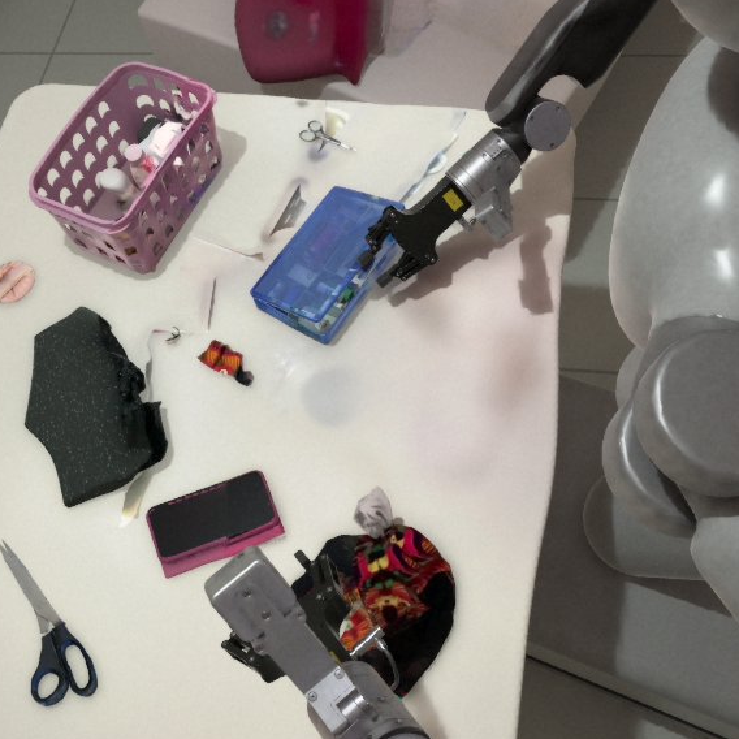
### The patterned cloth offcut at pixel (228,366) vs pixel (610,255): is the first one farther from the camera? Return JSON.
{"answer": true}

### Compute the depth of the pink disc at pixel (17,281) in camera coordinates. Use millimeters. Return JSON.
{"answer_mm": 1201}

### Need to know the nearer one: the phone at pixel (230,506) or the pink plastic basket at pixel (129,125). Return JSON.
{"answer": "phone"}

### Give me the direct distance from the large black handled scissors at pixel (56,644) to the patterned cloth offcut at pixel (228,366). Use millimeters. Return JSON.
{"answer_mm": 390}

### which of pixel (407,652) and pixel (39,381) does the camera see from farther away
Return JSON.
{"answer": "pixel (39,381)"}

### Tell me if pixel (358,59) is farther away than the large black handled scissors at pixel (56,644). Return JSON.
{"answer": true}

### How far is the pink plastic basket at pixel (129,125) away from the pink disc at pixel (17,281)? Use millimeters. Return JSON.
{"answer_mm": 278}

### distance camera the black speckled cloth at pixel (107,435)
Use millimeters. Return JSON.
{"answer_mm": 1039}

